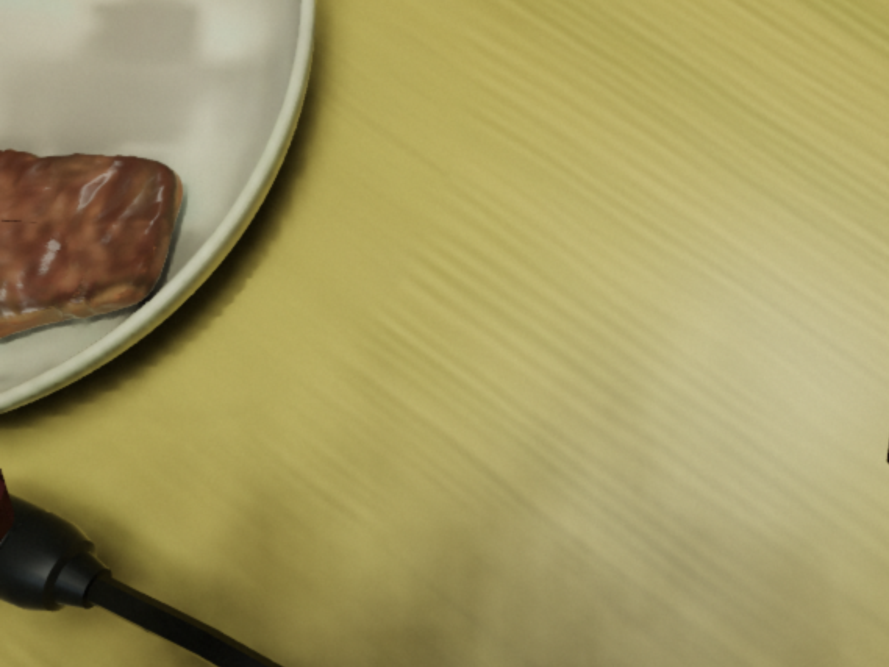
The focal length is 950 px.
Quick one: is the black power cord leftward of the tool tip? Write 1 for yes and 0 for no.
1
The spot at pixel (114, 464): left or right of the hand?
I'd say left.
Where does the spot at pixel (202, 150) sit laterally compared with the fingertips?
Something like 2.5 in to the left.
So if I just push forward from here, do I pass within 1.3 in of the spot at pixel (291, 156)? Write 1 for yes and 0 for no.
0
2 in forward along the gripper axis — would that still leave it short of the black power cord? Write 1 for yes and 0 for no.
1
I need the approach-axis distance from the fingertips to the spot at pixel (202, 150).
Something like 7.3 in.
Still short of the spot at pixel (114, 464) after the jaws advance 4 in straight ahead? Write 1 for yes and 0 for no.
1
